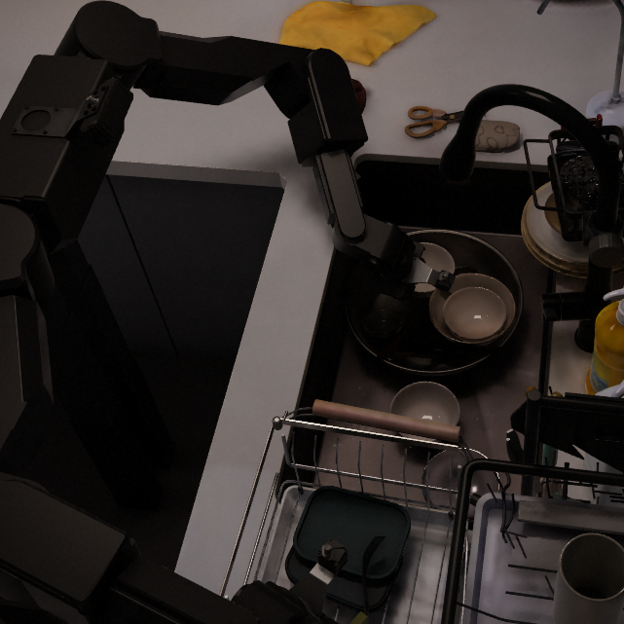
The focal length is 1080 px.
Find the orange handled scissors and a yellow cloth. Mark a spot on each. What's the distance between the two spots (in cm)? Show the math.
Orange handled scissors: at (437, 114), depth ≈ 196.6 cm
Yellow cloth: at (307, 30), depth ≈ 215.1 cm
Difference across the image ≈ 31.1 cm
Depth difference = 215.1 - 196.6 = 18.5 cm
Straight-line distance = sqrt(difference across the image^2 + depth difference^2) = sqrt(31.1^2 + 18.5^2) = 36.2 cm
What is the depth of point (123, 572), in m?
1.064
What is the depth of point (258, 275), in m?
2.223
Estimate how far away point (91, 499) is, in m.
2.219
